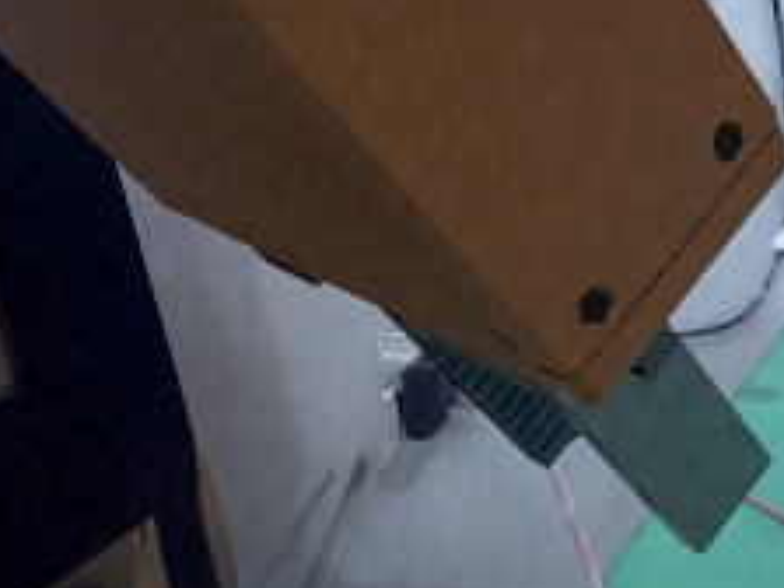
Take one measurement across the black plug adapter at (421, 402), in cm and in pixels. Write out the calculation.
True size ~ 7.4 cm
Endpoints: (421, 364), (421, 440)
Apparent size = 440 - 364 = 76 px
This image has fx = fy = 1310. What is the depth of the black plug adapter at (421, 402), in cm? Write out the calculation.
Distance from the camera = focal length * true size / apparent size = 1310 * 7.4 / 76 = 127.6 cm
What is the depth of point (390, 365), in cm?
132.1
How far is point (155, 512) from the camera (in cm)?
108.3
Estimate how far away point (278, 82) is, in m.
0.135
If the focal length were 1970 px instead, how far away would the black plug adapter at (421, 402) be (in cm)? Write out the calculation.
Distance from the camera = focal length * true size / apparent size = 1970 * 7.4 / 76 = 191.8 cm
